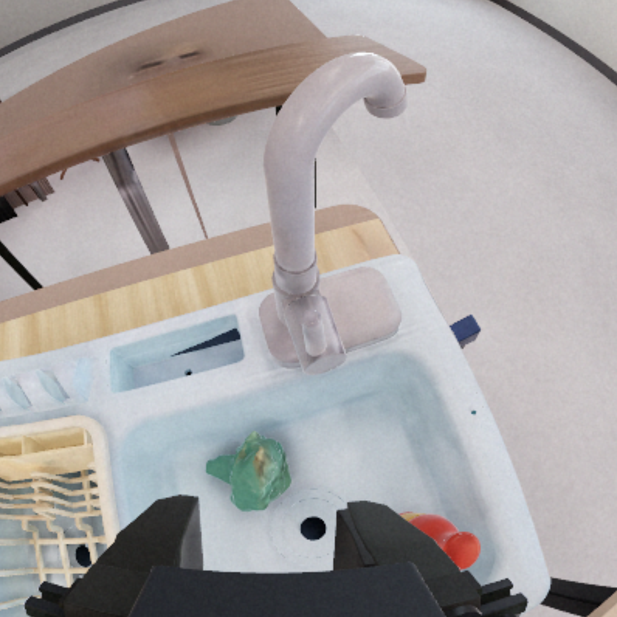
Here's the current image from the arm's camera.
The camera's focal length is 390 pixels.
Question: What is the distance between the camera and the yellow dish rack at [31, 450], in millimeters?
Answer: 207 mm.

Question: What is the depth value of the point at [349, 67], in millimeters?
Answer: 121 mm.

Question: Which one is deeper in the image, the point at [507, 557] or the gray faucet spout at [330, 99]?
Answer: The point at [507, 557].

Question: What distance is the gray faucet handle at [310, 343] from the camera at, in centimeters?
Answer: 17.3 cm.

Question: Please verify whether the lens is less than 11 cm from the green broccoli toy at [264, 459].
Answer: No.

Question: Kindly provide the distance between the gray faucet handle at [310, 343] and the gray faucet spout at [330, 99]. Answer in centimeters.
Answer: 10.3 cm.

